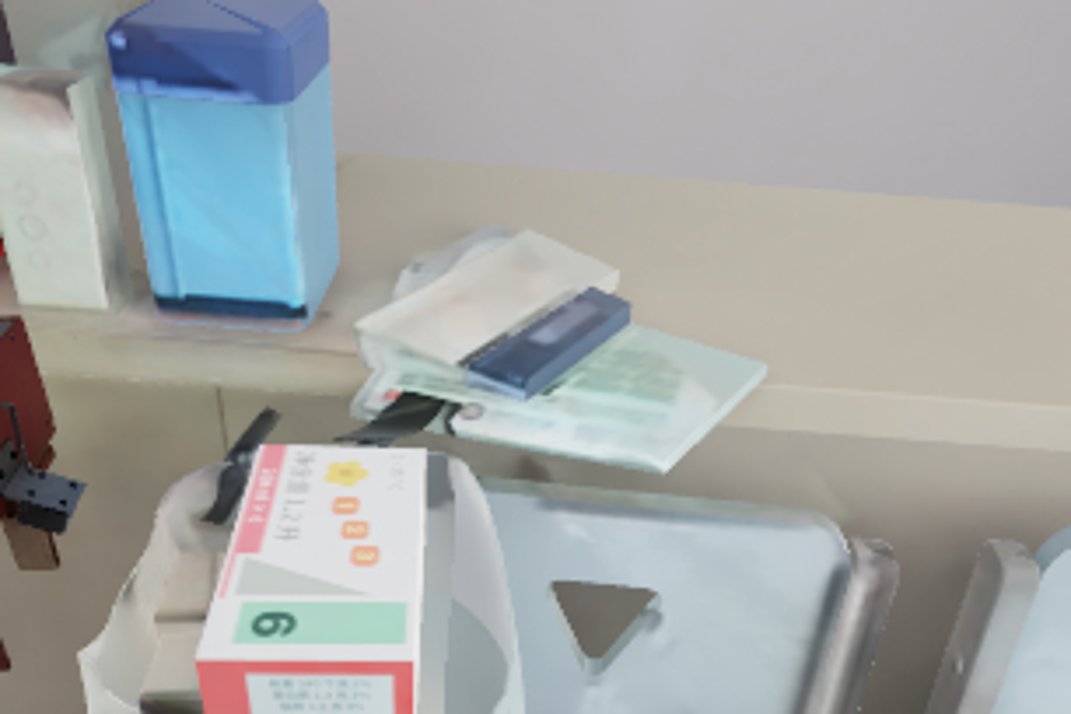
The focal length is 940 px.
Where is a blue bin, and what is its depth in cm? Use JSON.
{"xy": [267, 103], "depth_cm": 57.7}
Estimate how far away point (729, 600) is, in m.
0.650
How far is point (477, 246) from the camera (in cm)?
79.4
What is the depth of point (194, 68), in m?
0.567
